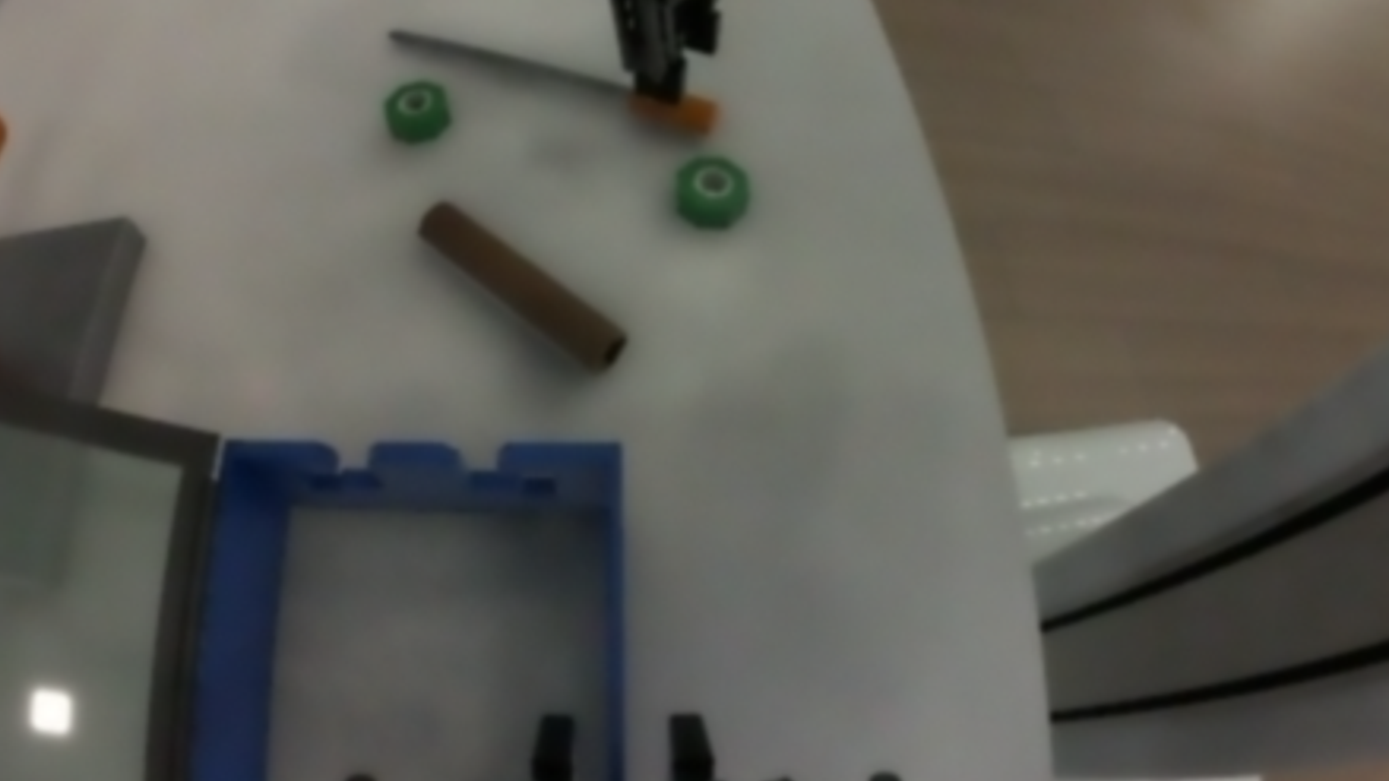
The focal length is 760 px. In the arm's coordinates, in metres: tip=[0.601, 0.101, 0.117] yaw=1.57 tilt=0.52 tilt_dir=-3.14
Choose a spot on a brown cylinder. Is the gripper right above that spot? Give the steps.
Brown cylinder: at (609, 339)
Going straight down, the gripper lands at: (619, 747)
Offset right in the picture ≈ -0.002 m
Offset up in the picture ≈ 0.119 m
Picture right, in the arm's axes = (cos(yaw), sin(yaw)) = (cos(1.57), sin(1.57)) = (0.001, 1.000)
Picture up, in the arm's axes = (-sin(yaw), cos(yaw)) = (-1.000, 0.001)
Move = offset right × picture right + offset up × picture up = -0.002 × (0.001, 1.000) + 0.119 × (-1.000, 0.001) = (-0.119, -0.002) m
New position = tip + move = (0.601, 0.101) + (-0.119, -0.002) = (0.482, 0.099) m
Length of the move = √((-0.119)² + (-0.002)²) = 0.119 m
Lined up (within 0.02 m)? 0.119 ≥ 0.02, so no
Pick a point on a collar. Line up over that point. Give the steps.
Collar: at (697, 184)
Going straight down, the gripper lands at: (619, 747)
Offset right in the picture ≈ 0.030 m
Offset up in the picture ≈ 0.187 m
Picture right, in the arm's axes = (cos(yaw), sin(yaw)) = (cos(1.57), sin(1.57)) = (0.001, 1.000)
Picture up, in the arm's axes = (-sin(yaw), cos(yaw)) = (-1.000, 0.001)
Move = offset right × picture right + offset up × picture up = 0.030 × (0.001, 1.000) + 0.187 × (-1.000, 0.001) = (-0.187, 0.030) m
New position = tip + move = (0.601, 0.101) + (-0.187, 0.030) = (0.414, 0.131) m
Length of the move = √((-0.187)² + 0.030²) = 0.189 m
Lined up to begin with (within 0.02 m)? 0.189 ≥ 0.02, so no
